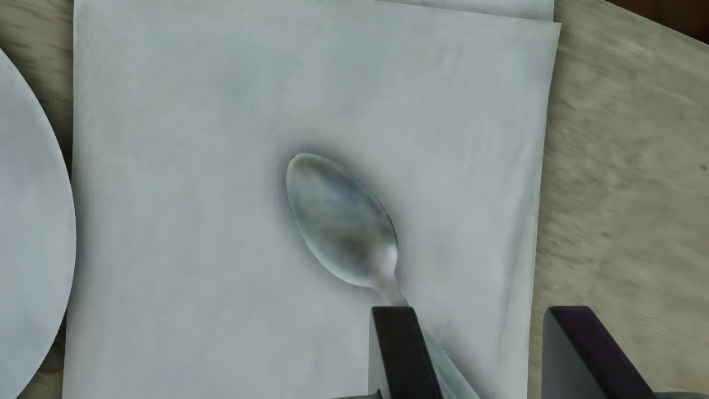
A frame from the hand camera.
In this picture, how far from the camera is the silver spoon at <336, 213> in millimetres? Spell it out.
Three hundred forty-one millimetres.

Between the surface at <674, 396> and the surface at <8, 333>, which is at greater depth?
The surface at <8, 333>.

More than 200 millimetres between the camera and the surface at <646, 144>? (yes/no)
Yes.

